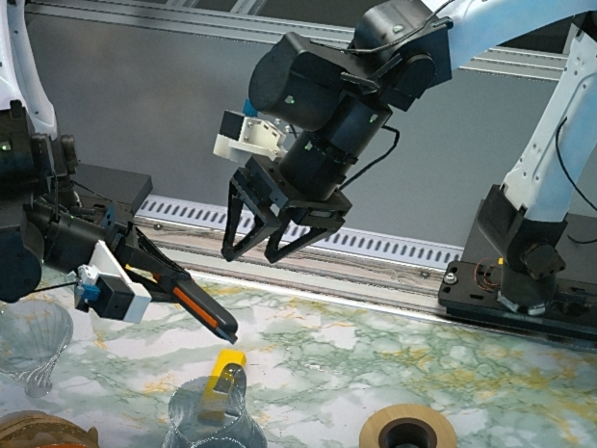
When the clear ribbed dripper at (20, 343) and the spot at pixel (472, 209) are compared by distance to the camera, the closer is the clear ribbed dripper at (20, 343).
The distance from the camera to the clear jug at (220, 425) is 1.2 m.
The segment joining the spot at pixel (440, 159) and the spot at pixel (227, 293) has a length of 0.4 m.
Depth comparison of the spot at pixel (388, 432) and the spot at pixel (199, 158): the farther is the spot at pixel (199, 158).
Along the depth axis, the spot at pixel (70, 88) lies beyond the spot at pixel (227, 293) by 0.4 m.
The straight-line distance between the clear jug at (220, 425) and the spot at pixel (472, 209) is 0.5 m.
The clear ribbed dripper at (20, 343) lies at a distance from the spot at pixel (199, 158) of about 0.4 m.
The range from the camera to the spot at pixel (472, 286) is 1.4 m.
